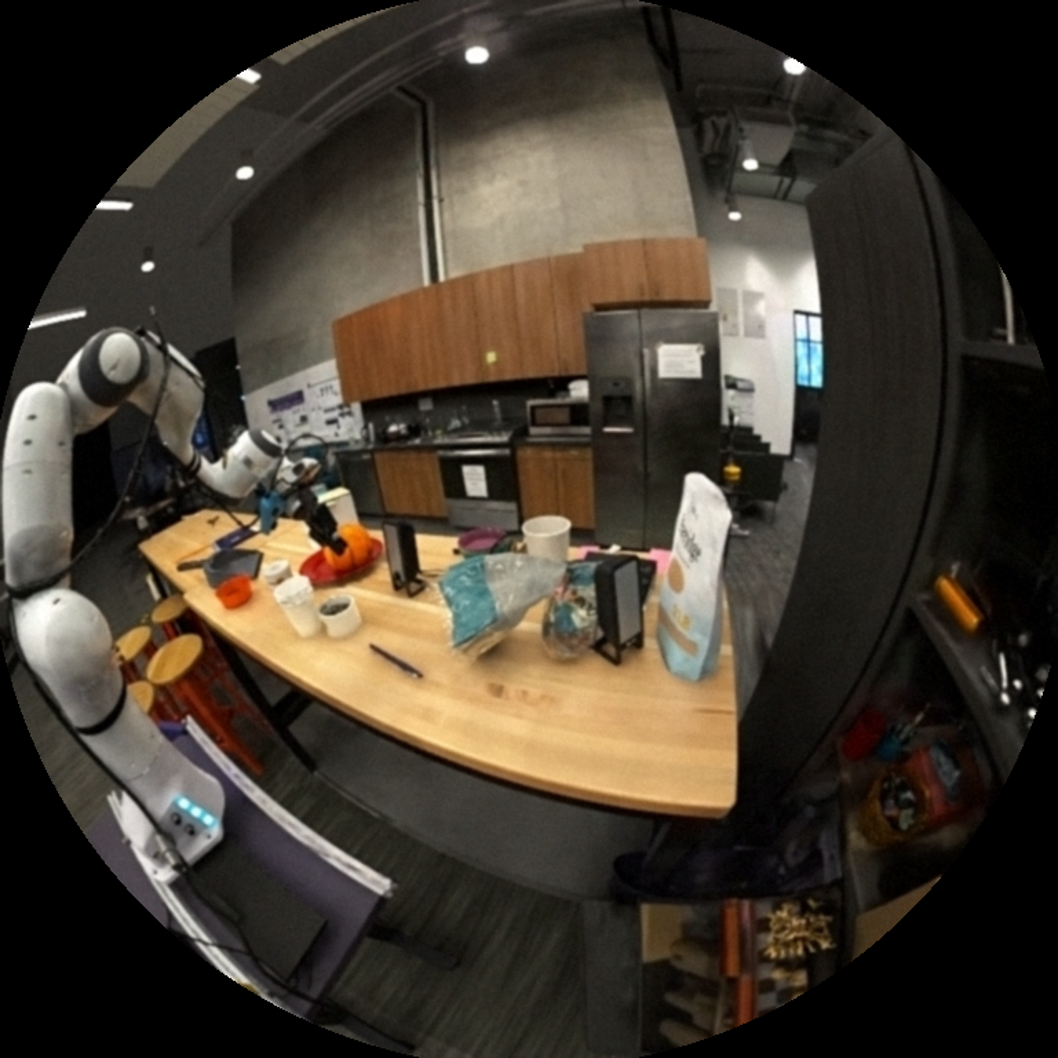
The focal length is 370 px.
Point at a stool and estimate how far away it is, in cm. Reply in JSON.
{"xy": [179, 661], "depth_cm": 98.0}
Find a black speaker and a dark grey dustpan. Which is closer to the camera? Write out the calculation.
Black speaker: at (628, 615), depth ~ 52.4 cm
Dark grey dustpan: at (233, 564), depth ~ 102.6 cm
Depths: 52.4 < 102.6
Closer to the camera: black speaker
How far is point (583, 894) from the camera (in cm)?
80.0
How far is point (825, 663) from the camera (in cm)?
61.0
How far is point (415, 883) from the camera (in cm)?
84.4
